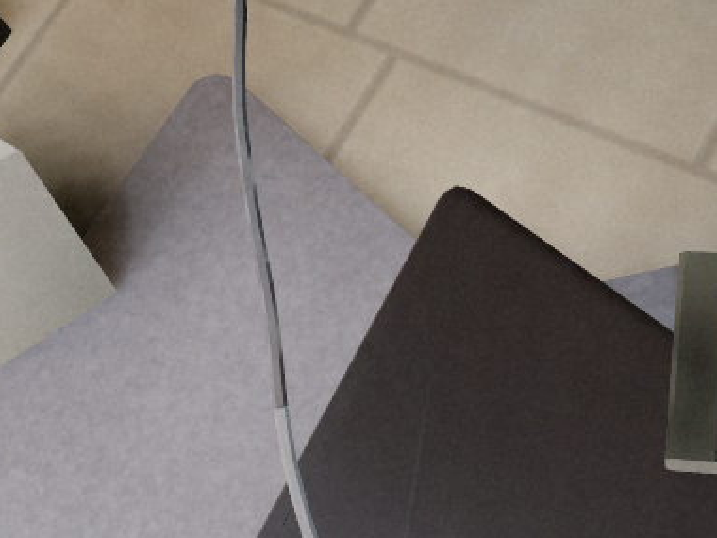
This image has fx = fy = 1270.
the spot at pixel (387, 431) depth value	45.8cm
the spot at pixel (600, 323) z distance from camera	45.1cm
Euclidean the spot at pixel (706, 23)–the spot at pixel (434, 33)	23.6cm
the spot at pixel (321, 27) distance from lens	117.6cm
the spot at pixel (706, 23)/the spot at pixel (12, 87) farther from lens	the spot at pixel (12, 87)
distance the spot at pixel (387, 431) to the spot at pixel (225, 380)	59.3cm
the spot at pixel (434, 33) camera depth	114.1cm
